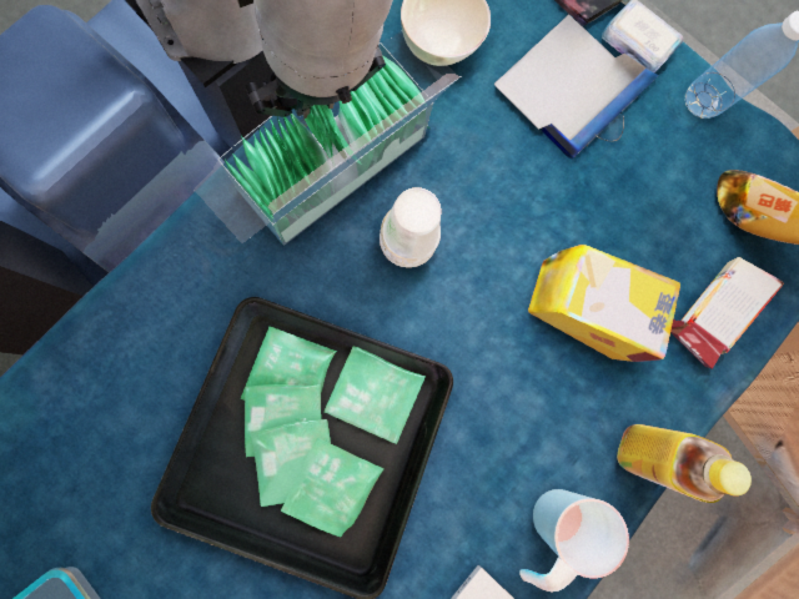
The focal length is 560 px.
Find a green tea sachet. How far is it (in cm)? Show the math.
Location: (290, 407)
Endpoints: (244, 420), (318, 420)
Size in the image = 318 - 244 = 74 px
Real size ~ 8.6 cm
Depth = focal length * real size / size in the image = 560 * 8.6 / 74 = 65.1 cm
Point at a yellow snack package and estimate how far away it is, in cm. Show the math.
Location: (599, 317)
Endpoints: (538, 278), (670, 330)
Size in the image = sqrt((670 - 538)**2 + (330 - 278)**2) = 142 px
Real size ~ 16.5 cm
Depth = focal length * real size / size in the image = 560 * 16.5 / 142 = 65.1 cm
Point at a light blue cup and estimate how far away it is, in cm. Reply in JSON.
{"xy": [583, 532], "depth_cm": 67.0}
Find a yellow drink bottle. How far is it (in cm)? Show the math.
Location: (694, 457)
Endpoints: (665, 486), (686, 433)
Size in the image = sqrt((686 - 665)**2 + (486 - 433)**2) = 57 px
Real size ~ 5.9 cm
Depth = focal length * real size / size in the image = 560 * 5.9 / 57 = 58.0 cm
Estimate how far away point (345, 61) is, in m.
0.38
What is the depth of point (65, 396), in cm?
67.0
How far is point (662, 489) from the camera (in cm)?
69.9
